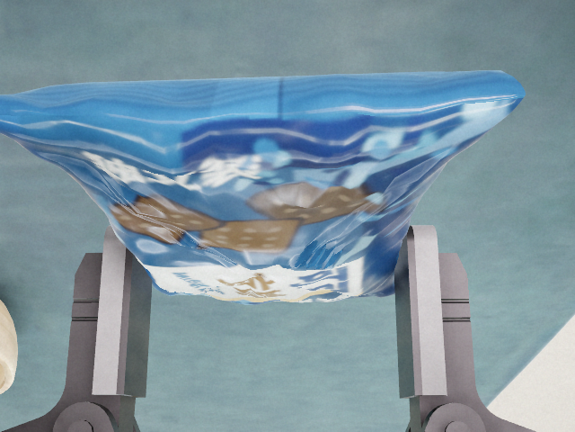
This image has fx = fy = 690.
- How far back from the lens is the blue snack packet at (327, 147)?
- 80 millimeters.
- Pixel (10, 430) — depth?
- 145 millimeters.
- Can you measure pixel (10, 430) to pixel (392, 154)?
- 108 millimeters.
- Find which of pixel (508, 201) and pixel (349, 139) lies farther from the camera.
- Pixel (508, 201).
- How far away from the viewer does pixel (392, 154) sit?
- 82 millimeters.
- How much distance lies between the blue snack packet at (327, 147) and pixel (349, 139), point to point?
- 3 millimeters.
